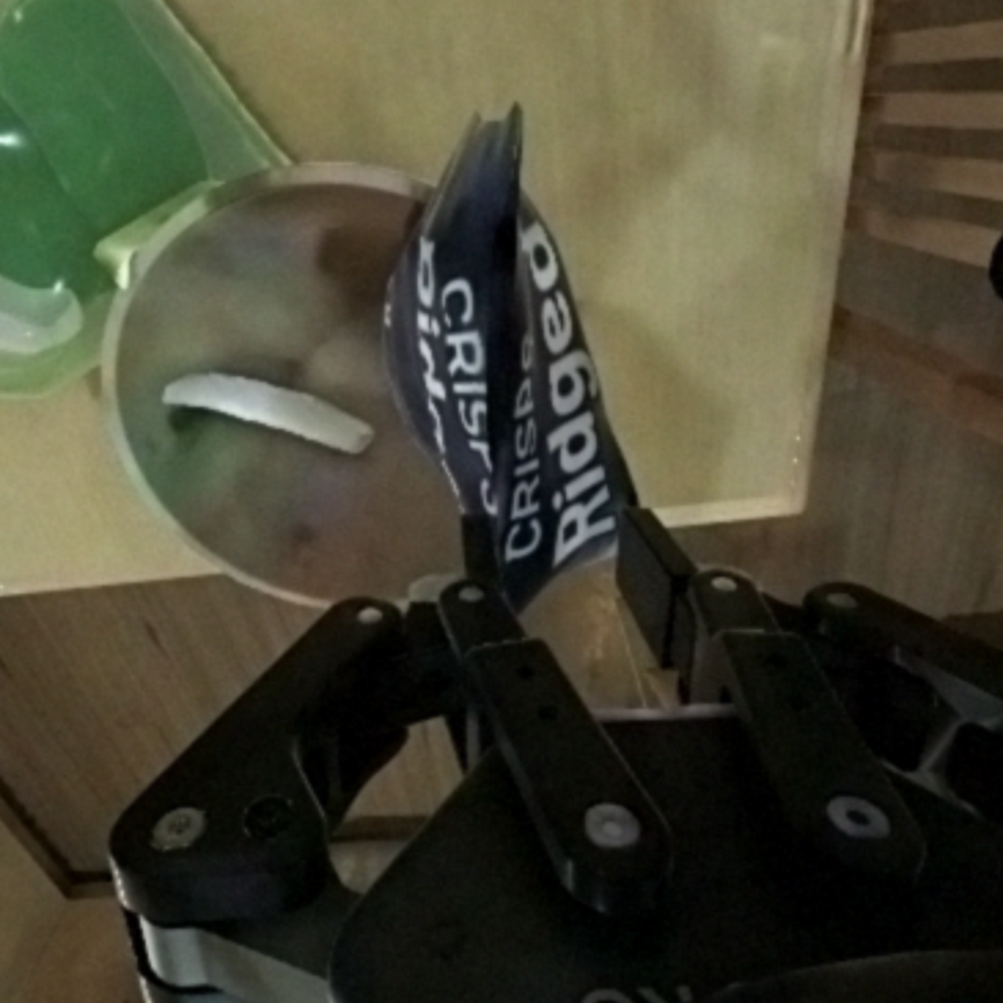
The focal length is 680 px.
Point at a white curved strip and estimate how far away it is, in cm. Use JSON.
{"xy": [240, 397], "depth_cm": 46.8}
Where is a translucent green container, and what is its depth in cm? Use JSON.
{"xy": [4, 196], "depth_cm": 32.4}
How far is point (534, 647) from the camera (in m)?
0.101
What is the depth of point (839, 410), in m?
1.318
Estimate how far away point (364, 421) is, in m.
0.521
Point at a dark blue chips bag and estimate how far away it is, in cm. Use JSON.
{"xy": [490, 405], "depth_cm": 21.6}
